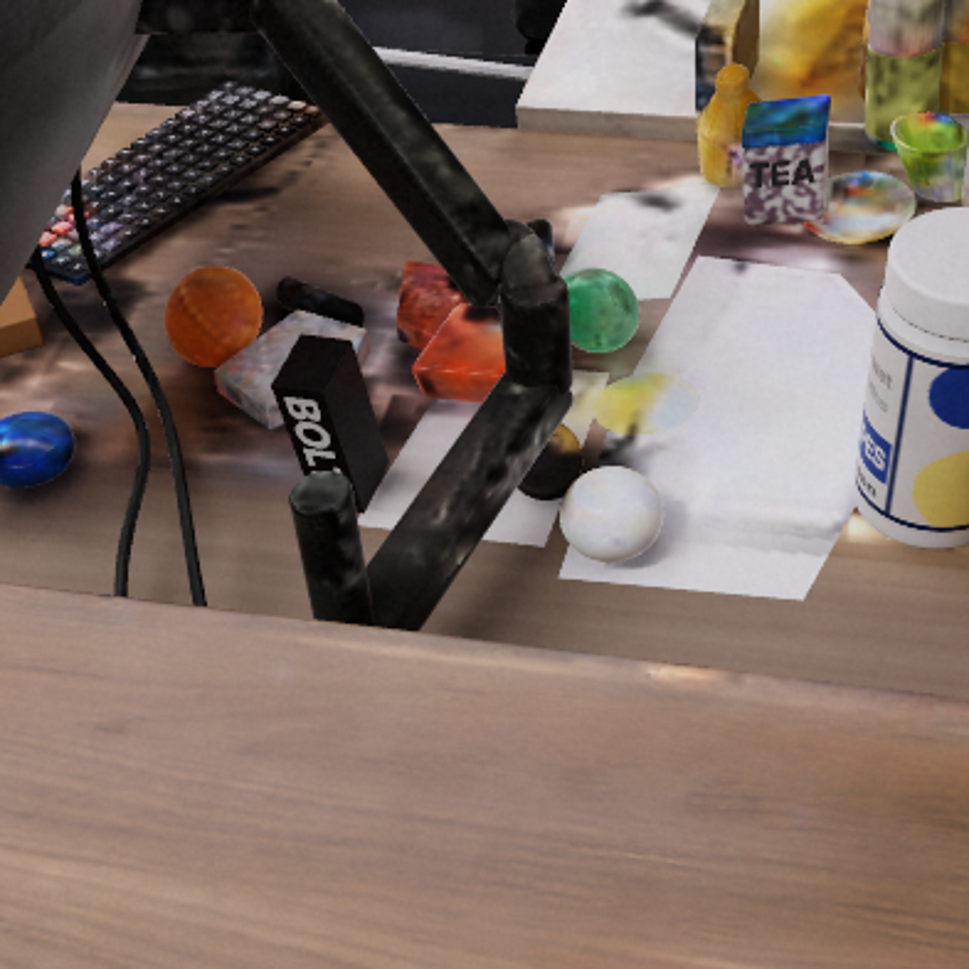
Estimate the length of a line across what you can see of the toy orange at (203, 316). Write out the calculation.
True span ≈ 7.2 cm
Endpoints: (165, 316), (260, 316)
Span in pixels = 260 − 165 = 95 px
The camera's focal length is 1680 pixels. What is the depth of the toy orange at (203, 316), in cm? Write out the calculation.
Distance from the camera = focal length × true span / span in pixels = 1680 × 7.2 / 95 = 127.3 cm
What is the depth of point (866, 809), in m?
0.81
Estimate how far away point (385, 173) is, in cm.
110.3
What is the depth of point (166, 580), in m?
1.18
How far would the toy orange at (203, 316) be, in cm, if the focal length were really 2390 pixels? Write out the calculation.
Distance from the camera = focal length × true span / span in pixels = 2390 × 7.2 / 95 = 181.1 cm
